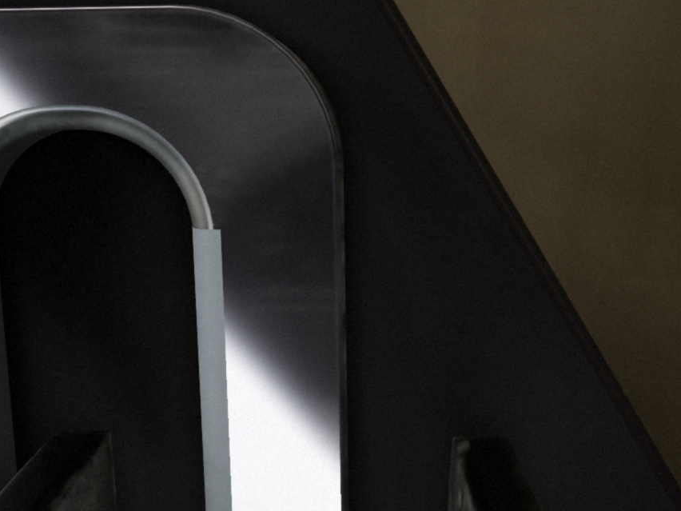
closest to cam between the point at (276,53) and the point at (421,483)? -> point at (276,53)
What's the length of the vector from the point at (640,4) to the point at (421,483), in inches? Just the number. -> 31.0
Check whether the point at (640,4) lies at a greater depth than the point at (214,386). -> yep
What distance separates the point at (41,274) from the point at (607,345), in inches? Just the number. -> 32.2
how far away is the point at (607,345) from the camera in this shot
Report lengths in inches. Just the number. -> 34.9
Distance of the point at (41,274) from the lens, in inches? Just the number. -> 5.2
